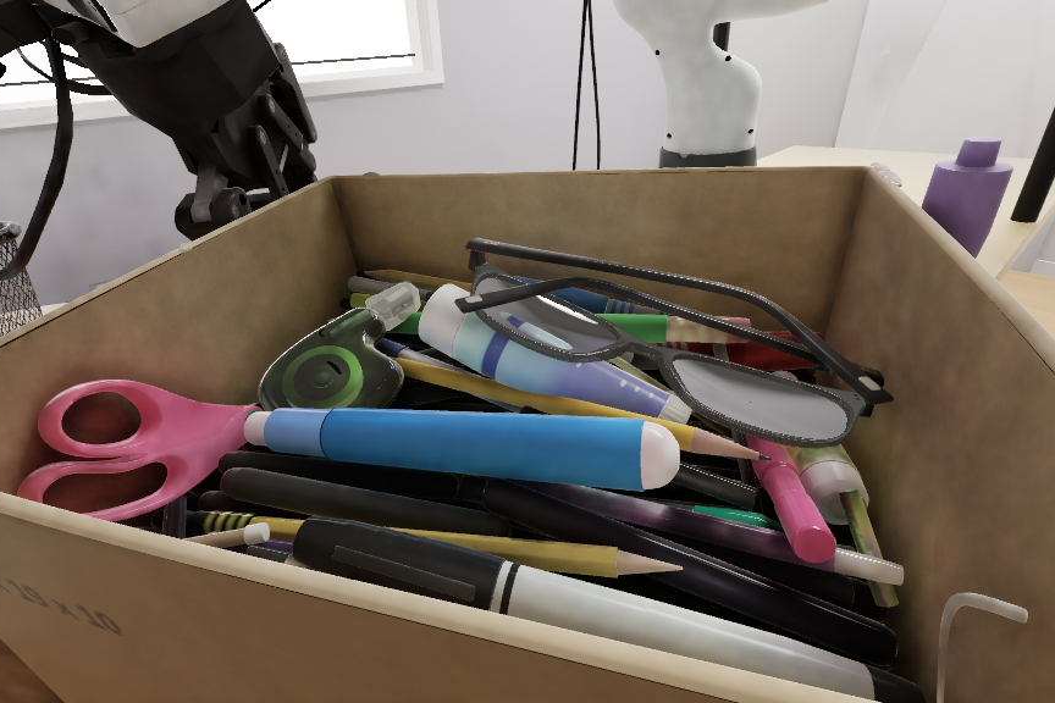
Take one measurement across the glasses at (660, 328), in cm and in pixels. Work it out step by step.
Physical size: about 14.0 cm
Opposite edges: (470, 253), (871, 412)
Apparent size = sqrt((871 - 470)^2 + (412 - 253)^2) = 431 px
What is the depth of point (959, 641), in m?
0.103
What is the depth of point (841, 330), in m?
0.201
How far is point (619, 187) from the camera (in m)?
0.222
